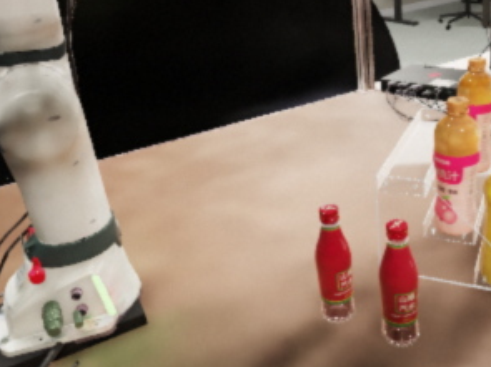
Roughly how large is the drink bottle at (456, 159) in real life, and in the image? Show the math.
True size ≈ 15.0 cm
Edge pixels: (456, 112), (456, 210)
Apparent size = 210 - 112 = 98 px
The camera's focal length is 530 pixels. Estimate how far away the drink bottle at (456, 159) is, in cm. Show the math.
Distance from the camera = focal length * true size / apparent size = 530 * 15.0 / 98 = 81.1 cm
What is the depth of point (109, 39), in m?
1.41
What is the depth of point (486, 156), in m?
0.97
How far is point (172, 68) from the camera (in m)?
1.51
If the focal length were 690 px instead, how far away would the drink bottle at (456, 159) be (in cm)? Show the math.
Distance from the camera = focal length * true size / apparent size = 690 * 15.0 / 98 = 105.6 cm
